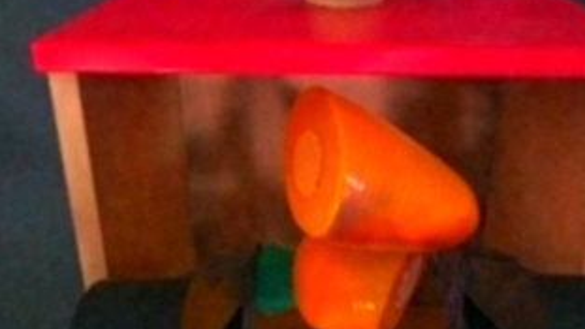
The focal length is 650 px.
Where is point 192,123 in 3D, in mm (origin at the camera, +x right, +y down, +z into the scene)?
(-32, -14, 214)

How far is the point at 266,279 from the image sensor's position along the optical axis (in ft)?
0.575

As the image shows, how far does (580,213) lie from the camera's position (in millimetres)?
138

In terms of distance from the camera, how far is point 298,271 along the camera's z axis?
0.172 meters

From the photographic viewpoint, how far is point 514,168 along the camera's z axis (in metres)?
0.188

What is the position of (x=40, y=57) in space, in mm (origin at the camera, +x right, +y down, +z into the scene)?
(-45, -19, 120)

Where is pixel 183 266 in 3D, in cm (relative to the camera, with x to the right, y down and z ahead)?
(-3.5, 3.3, 21.5)

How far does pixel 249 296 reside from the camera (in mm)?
169

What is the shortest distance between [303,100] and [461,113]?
0.072m

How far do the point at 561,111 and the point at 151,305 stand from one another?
100mm

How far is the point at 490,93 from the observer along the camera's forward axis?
0.669 feet

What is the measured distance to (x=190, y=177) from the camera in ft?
0.730

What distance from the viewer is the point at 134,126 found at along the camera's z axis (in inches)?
6.32

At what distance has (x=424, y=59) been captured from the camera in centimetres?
11.6
